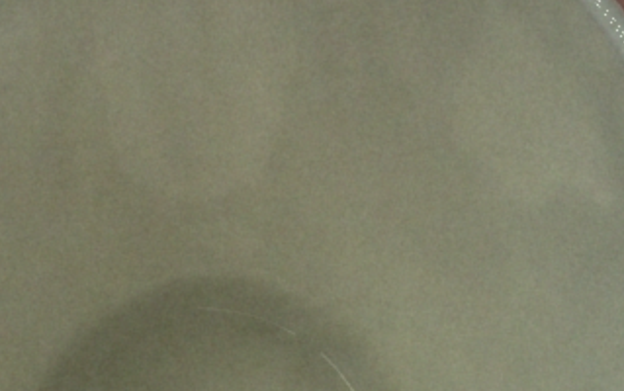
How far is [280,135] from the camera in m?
0.150

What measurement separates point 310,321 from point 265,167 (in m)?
0.033

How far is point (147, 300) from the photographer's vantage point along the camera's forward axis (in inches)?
6.96

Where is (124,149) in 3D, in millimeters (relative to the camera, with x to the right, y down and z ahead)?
(-26, -6, 149)

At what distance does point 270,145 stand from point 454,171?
0.029 m

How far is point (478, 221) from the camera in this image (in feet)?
0.445

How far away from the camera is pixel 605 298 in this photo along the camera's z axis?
0.106 meters

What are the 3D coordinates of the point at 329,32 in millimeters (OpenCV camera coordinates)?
(2, -20, 131)

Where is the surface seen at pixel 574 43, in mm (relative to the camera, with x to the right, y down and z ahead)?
(25, -14, 104)

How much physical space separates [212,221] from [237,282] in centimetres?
1.5

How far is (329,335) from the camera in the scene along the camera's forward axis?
6.98 inches

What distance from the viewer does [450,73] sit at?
4.89 inches

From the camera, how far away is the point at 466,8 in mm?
115

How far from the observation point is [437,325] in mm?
154

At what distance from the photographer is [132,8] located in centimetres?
12.7
